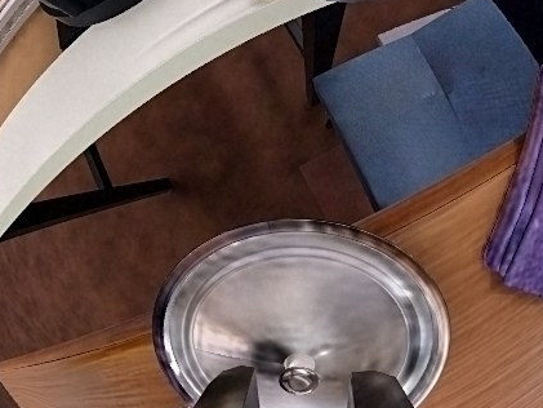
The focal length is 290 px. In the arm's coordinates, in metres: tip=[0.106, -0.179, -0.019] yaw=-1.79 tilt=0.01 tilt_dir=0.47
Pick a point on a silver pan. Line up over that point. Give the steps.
Silver pan: at (385, 245)
Spot straight below the gripper: (302, 388)
Error right in the image ~ 0.024 m
Error up in the image ~ 0.046 m
Image right, in the arm's axes = (cos(yaw), sin(yaw)) = (cos(-1.79), sin(-1.79)) = (-0.217, -0.976)
Image up, in the arm's axes = (-sin(yaw), cos(yaw)) = (0.976, -0.217)
Move = error right * image right + error up * image up = 0.024 * (-0.217, -0.976) + 0.046 * (0.976, -0.217) = (0.040, -0.033) m
Goal = tip + move = (0.106, -0.179) + (0.040, -0.033) = (0.146, -0.212) m
Distance to move = sqrt(0.040**2 + (-0.033)**2) = 0.052 m
Already lined up (within 0.02 m)? 0.052 >= 0.02, so no
